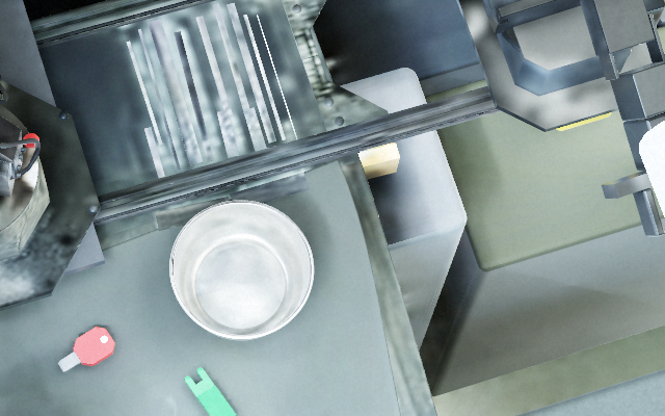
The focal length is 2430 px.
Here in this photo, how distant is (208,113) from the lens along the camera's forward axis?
2093 millimetres

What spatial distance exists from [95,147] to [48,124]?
1.95 inches

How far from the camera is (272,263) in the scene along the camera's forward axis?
6.740ft

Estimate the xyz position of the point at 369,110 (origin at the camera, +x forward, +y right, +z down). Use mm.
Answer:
(2098, 32, -84)

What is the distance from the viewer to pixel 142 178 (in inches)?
81.59

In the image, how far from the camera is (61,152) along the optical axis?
6.708 ft

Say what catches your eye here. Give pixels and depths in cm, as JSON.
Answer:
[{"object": "fork", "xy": [205, 392], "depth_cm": 201.0}, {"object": "metal bowl", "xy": [236, 297], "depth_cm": 204.3}, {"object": "key", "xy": [87, 353], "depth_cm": 201.6}]

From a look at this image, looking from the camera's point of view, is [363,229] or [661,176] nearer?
[661,176]

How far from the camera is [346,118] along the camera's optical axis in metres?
2.095

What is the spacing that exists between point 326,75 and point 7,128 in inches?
13.38

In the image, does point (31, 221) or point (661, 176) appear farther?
point (31, 221)

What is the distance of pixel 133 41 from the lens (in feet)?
6.918

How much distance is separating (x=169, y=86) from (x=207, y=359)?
0.798 feet

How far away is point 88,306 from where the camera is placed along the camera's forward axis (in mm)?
2035

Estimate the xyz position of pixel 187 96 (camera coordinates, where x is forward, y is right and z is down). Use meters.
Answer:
(2.096, -0.125, -0.096)

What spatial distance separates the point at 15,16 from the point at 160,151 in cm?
17.0

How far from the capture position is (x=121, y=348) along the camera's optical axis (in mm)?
2026
